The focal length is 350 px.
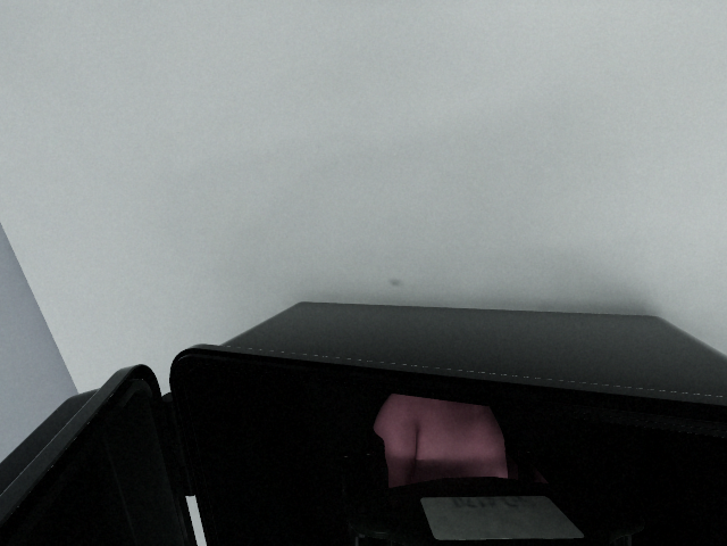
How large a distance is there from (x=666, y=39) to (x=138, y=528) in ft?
0.996

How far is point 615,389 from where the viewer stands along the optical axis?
0.323 feet

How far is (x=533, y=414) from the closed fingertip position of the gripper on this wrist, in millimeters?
58

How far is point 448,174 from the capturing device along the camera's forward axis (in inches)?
7.39

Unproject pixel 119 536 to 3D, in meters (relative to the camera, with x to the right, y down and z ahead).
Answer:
(-0.105, 0.113, 0.143)

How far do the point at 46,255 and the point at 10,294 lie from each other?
62 mm

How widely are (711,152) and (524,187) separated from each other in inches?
2.74

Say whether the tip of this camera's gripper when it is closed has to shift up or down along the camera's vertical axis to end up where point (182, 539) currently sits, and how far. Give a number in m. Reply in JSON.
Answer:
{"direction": "down", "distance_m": 0.033}

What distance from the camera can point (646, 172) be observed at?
16.5 cm

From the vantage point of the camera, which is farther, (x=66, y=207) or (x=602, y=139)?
(x=66, y=207)

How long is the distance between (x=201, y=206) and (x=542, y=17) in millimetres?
217

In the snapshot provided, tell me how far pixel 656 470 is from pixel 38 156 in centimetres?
46.6

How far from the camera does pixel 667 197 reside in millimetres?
165

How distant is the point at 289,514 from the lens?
226 mm

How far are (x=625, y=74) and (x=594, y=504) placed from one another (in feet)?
0.549

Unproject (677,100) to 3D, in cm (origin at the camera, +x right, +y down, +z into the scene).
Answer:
(12.9, -7.2, 15.6)

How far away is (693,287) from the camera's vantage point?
17.1 cm

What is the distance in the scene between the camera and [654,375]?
11.6 cm

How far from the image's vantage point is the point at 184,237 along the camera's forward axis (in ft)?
0.817

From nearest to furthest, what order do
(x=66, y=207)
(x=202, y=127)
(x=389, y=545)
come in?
(x=389, y=545), (x=202, y=127), (x=66, y=207)

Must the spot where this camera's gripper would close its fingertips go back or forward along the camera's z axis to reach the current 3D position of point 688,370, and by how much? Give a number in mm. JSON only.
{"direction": "back", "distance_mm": 62}

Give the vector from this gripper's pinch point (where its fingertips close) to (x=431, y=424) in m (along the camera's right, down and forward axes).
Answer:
(-0.006, -0.021, -0.023)

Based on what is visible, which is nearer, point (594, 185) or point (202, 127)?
point (594, 185)

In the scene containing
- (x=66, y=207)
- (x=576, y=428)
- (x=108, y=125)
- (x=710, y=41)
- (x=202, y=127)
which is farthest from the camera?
(x=66, y=207)

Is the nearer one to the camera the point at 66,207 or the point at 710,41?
the point at 710,41

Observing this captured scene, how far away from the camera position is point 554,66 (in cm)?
16.4

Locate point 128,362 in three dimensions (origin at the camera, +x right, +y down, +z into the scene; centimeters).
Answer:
(-21.5, 8.1, 30.4)
